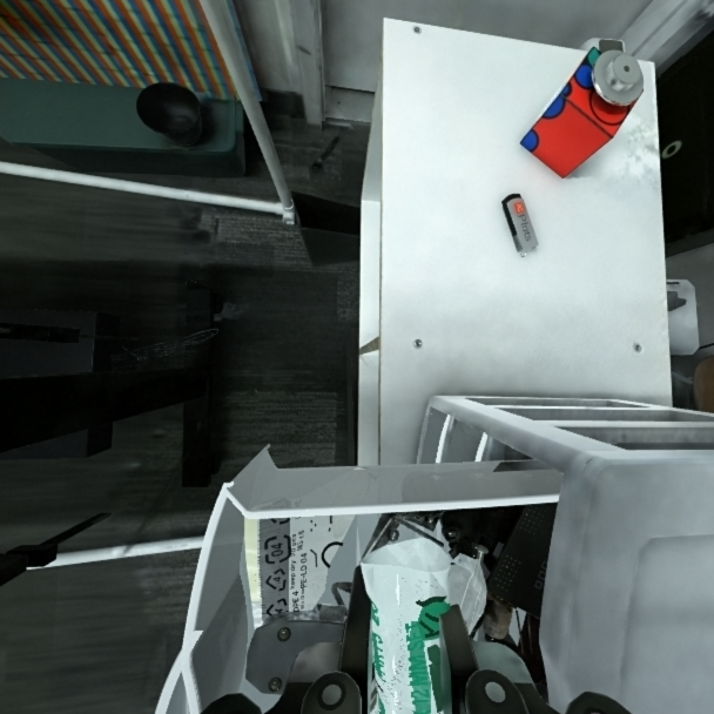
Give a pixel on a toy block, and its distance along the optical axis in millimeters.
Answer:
[570,141], 235 millimeters

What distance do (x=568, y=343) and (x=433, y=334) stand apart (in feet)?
0.441

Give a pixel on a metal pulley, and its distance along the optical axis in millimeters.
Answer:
(613, 73), 194 millimeters

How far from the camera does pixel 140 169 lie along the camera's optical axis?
3.418 feet

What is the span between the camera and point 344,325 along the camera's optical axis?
3.621 feet

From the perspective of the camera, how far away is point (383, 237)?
263mm

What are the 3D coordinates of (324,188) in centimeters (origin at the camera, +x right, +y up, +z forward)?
(-10.3, 63.8, 110.0)

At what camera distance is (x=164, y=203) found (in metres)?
1.079

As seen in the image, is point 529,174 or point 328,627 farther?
point 529,174

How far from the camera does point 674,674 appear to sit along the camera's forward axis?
9.3cm

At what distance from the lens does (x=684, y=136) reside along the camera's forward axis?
677 millimetres

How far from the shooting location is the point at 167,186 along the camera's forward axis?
3.539 ft

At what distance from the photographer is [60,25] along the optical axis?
0.732 meters

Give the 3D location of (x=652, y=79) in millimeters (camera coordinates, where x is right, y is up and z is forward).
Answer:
(319, 299, 273)

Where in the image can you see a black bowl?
(181, 115)

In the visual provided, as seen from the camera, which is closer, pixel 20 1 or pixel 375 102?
pixel 375 102

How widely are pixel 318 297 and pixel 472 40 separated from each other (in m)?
0.871

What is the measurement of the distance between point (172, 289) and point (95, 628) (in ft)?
3.582

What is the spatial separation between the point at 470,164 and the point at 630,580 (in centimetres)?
31.0
